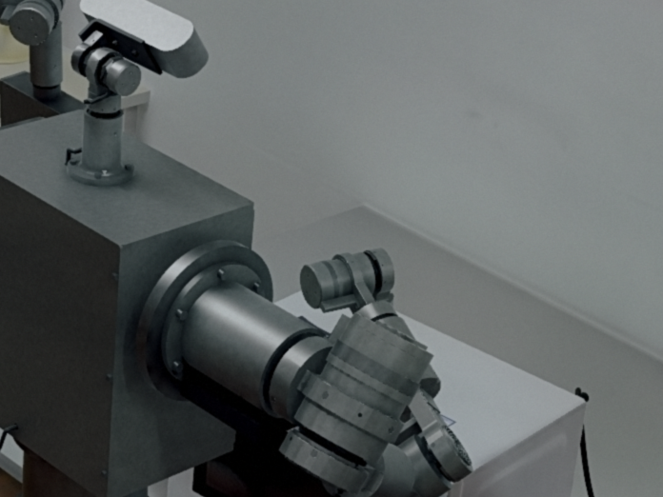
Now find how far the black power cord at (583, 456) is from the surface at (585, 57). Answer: I'd say 0.80 m.
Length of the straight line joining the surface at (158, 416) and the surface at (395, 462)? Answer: I get 0.25 m.
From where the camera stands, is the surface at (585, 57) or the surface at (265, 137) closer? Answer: I'd say the surface at (585, 57).
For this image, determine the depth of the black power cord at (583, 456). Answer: 2.75 m from the camera.
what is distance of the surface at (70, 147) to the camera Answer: Roughly 2.19 m.
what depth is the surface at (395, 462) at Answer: That's 2.08 m.
